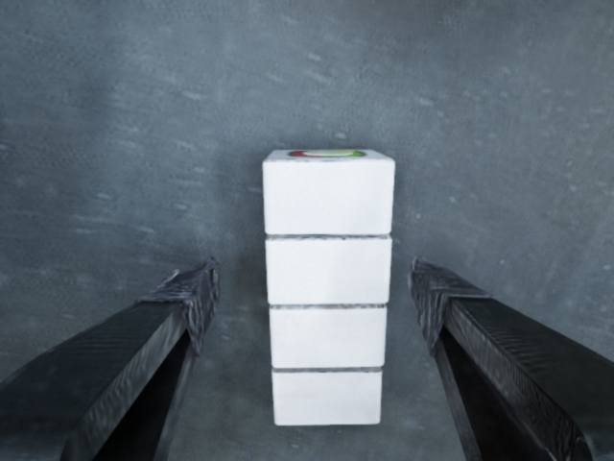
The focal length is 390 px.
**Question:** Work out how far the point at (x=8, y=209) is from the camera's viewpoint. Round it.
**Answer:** About 15 cm from the camera.

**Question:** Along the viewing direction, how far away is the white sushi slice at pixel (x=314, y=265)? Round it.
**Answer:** Roughly 12 cm from the viewpoint.

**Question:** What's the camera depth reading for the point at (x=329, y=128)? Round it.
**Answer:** About 14 cm from the camera.

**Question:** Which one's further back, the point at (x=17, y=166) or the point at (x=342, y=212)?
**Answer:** It would be the point at (x=17, y=166).

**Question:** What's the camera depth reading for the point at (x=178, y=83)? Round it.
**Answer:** Estimated at 14 cm.

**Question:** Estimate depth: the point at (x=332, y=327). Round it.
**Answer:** That's 12 cm.

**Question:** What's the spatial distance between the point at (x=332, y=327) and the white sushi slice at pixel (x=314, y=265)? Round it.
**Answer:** I get 2 cm.

